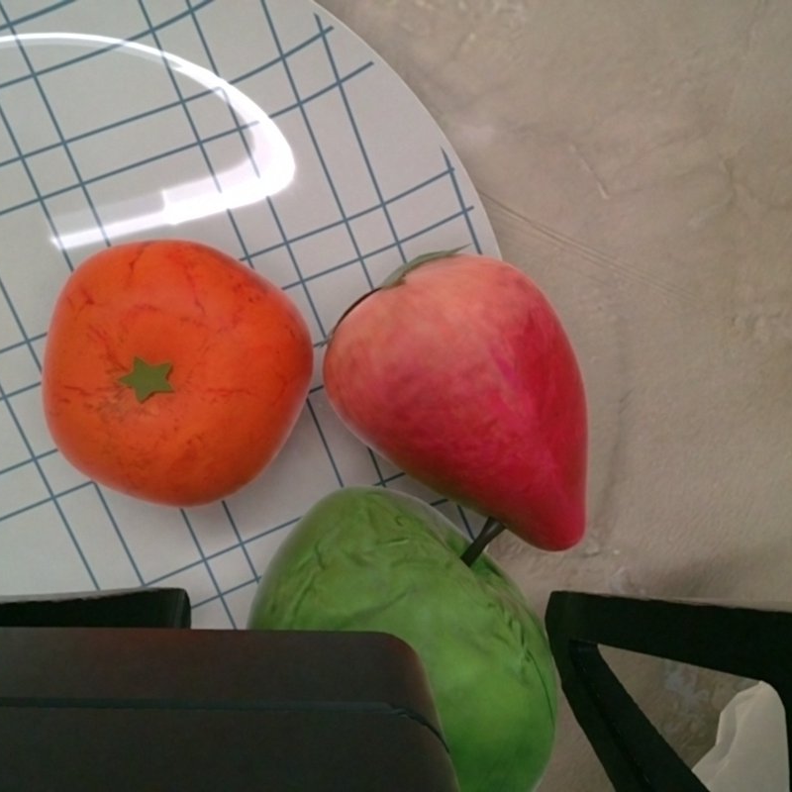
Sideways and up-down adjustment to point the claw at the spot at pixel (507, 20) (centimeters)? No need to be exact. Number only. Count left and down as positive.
[-5, -18]
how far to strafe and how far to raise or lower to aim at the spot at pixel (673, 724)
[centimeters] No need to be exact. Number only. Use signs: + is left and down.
[-12, 6]
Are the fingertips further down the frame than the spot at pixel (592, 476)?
yes
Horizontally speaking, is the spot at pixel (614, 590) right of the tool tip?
yes
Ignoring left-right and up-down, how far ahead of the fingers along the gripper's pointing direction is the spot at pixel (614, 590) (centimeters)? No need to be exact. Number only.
5
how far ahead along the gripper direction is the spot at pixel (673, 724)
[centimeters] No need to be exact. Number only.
6
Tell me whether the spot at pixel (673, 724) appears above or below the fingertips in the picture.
below
